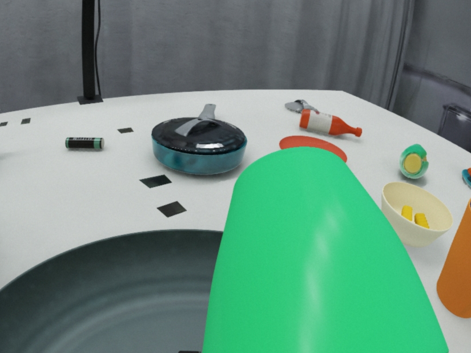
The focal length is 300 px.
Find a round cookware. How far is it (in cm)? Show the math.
Location: (170, 132)
Opposite edges: (152, 135), (244, 135)
Size in the image = 244 - 152 = 92 px
Physical size ≈ 10.9 cm
Depth = focal length · physical size / size in the image = 300 · 10.9 / 92 = 35.5 cm
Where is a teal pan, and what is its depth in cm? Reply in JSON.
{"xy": [198, 161], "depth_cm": 30.4}
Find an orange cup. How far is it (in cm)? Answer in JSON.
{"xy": [467, 260], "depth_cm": 14.9}
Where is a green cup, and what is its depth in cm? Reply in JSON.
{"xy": [304, 294], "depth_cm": 5.9}
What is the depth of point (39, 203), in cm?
24.8
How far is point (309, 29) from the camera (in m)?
1.25
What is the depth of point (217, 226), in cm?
24.9
